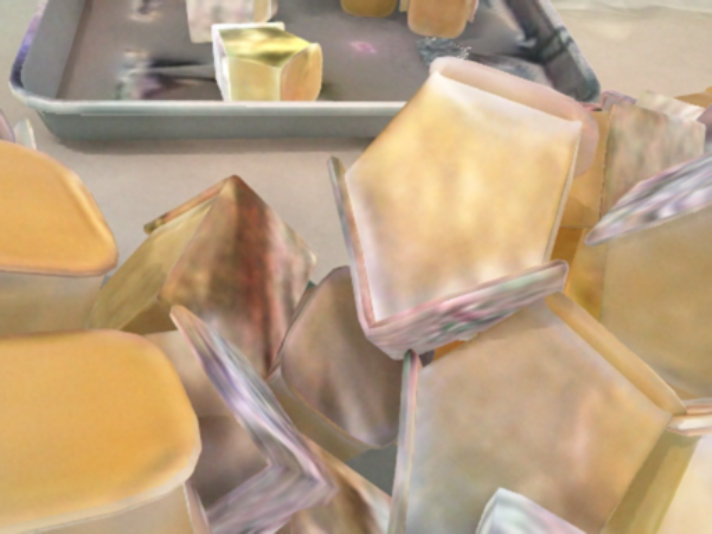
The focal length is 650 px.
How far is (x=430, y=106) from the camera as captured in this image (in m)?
0.182

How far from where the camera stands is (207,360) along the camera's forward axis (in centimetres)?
15.7

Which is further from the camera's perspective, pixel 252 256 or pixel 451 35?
pixel 451 35

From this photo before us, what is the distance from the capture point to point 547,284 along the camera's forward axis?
0.165 metres

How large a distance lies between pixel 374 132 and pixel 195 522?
14.14 inches

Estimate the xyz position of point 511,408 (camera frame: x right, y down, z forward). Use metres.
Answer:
(0.040, 0.037, 0.169)

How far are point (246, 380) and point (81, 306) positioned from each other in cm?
4.6

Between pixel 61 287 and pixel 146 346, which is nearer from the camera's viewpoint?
pixel 146 346

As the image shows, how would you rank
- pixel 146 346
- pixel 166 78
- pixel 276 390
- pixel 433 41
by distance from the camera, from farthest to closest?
1. pixel 433 41
2. pixel 166 78
3. pixel 276 390
4. pixel 146 346

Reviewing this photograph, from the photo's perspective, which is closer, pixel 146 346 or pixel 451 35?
pixel 146 346

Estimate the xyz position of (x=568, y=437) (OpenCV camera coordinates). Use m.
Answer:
(0.053, 0.043, 0.164)

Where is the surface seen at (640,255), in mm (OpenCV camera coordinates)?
(79, -3, 182)

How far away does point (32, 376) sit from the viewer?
4.32 inches

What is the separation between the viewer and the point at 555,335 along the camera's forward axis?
0.570 feet

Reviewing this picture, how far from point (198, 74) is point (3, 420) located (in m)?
0.449

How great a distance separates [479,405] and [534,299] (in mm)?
33

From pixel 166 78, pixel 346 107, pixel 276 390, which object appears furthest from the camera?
pixel 166 78

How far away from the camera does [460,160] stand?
17.5 cm

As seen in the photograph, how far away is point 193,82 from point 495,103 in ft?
1.218

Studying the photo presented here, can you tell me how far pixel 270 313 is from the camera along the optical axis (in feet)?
0.686

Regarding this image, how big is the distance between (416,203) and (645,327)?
79 mm

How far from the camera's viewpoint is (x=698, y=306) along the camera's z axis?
179mm

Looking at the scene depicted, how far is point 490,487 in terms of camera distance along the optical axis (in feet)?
0.536
